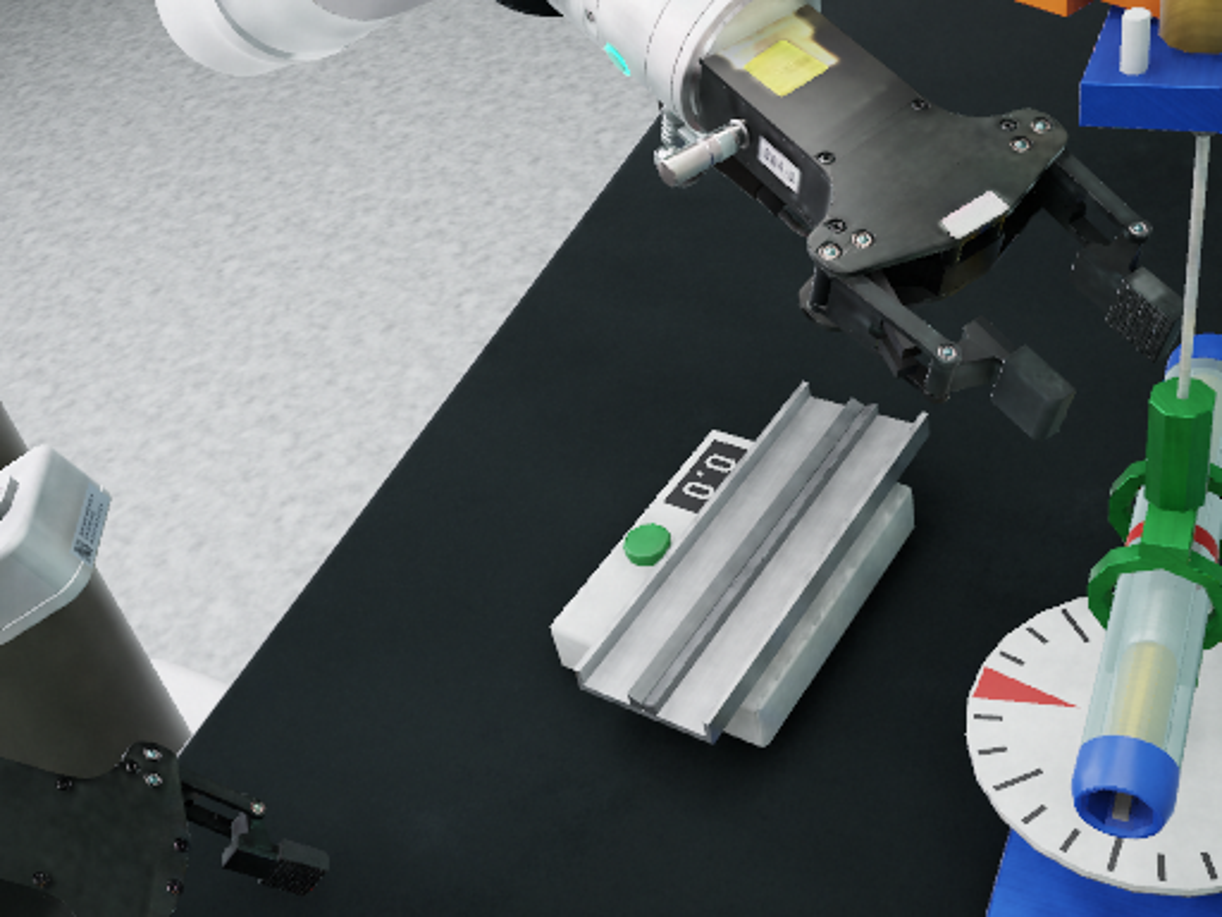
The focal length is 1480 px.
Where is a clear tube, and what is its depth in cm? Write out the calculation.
Location: (1144, 634)
Edges: (1091, 695), (1190, 712)
Apparent span = sqrt((1190 - 1091)**2 + (712 - 695)**2) = 100 px
Actual span ~ 2.3 cm
Depth = focal length * actual span / apparent span = 1480 * 2.3 / 100 = 34.0 cm
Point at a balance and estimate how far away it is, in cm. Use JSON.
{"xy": [714, 660], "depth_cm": 55.5}
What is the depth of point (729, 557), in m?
0.593
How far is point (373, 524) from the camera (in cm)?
70.8
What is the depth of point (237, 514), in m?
1.904
